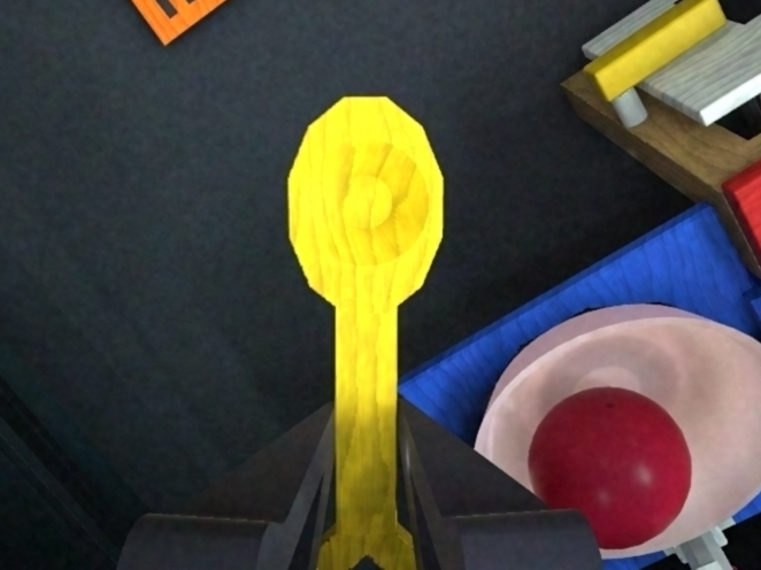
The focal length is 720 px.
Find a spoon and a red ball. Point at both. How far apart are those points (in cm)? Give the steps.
Spoon: at (338, 231), depth ≈ 16.1 cm
Red ball: at (587, 456), depth ≈ 21.3 cm
Gap across the image ≈ 9.7 cm
Depth gap = 21.3 − 16.1 = 5.2 cm
Distance = √(gap across the image² + depth gap²) = √(9.7² + 5.2²) = 11.0 cm
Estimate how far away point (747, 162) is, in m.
0.20
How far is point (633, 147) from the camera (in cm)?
26.5
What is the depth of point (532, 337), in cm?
22.4
